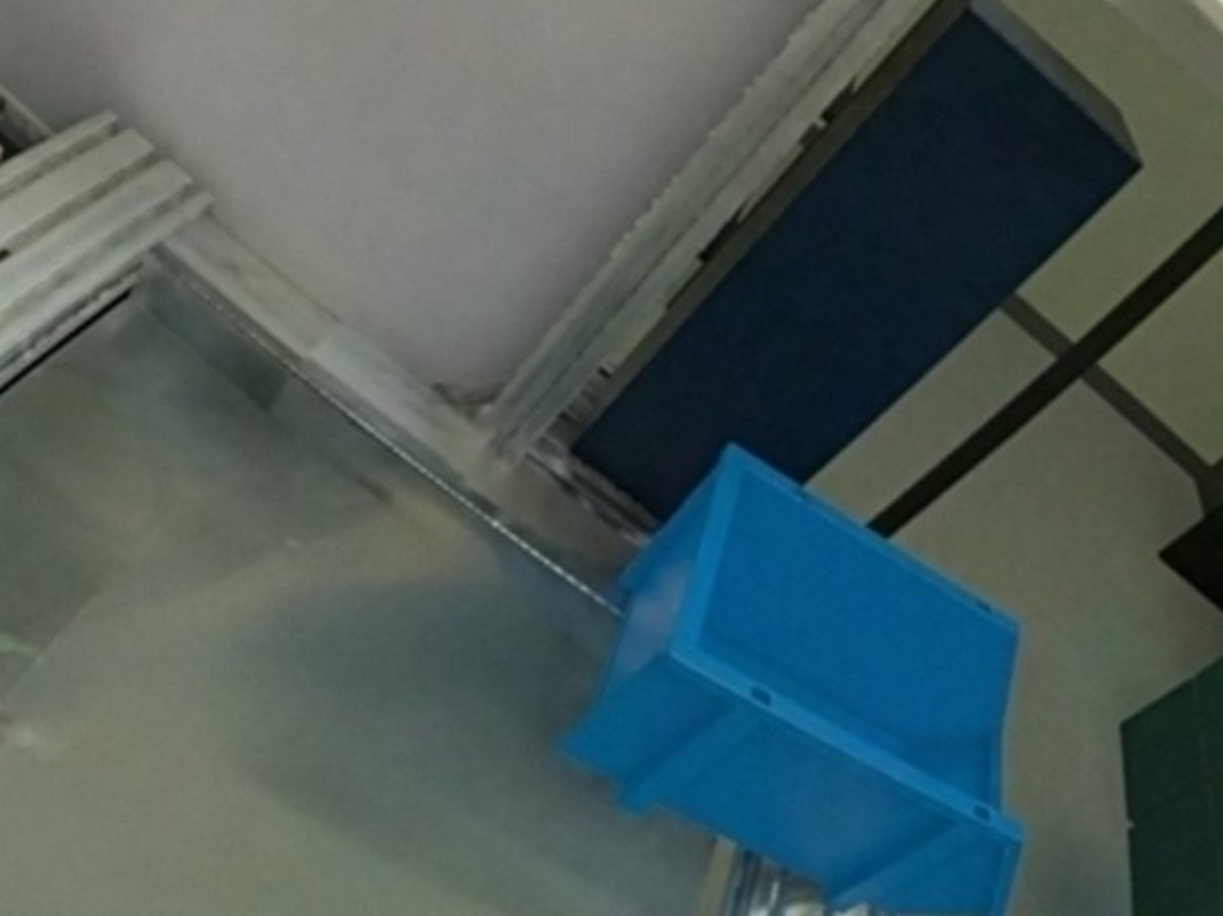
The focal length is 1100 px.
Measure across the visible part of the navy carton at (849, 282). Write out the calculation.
Real size ~ 12.6 cm
Edge pixels: (761, 204), (939, 362)
Size in the image = sqrt((939 - 761)**2 + (362 - 204)**2) = 238 px
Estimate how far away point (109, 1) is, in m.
0.536
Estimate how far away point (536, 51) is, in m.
0.498
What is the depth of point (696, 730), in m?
0.443
